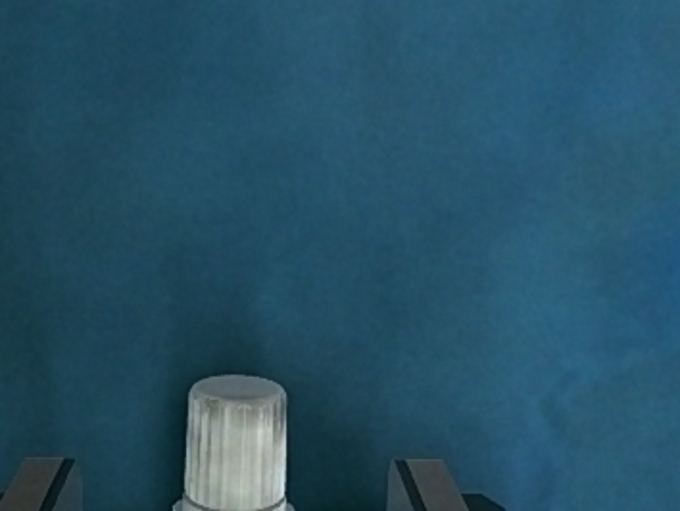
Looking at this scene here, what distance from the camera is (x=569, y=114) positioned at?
17.6 centimetres

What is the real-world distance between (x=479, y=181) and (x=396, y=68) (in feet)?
0.069

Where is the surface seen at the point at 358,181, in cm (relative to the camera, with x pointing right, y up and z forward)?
(0.3, 1.1, 17.6)

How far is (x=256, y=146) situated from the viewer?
173 millimetres

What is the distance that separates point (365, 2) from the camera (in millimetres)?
171

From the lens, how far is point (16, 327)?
175 millimetres

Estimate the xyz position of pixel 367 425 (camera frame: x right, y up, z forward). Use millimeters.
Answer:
(4, -27, 183)

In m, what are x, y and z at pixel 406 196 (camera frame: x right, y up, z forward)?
(0.010, 0.009, 0.177)

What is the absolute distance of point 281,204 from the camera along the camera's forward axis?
175 millimetres

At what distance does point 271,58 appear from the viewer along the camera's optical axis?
171mm

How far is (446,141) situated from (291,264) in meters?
0.030

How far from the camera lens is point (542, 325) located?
0.182 meters

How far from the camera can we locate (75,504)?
150 mm

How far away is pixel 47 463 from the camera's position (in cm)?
14.7
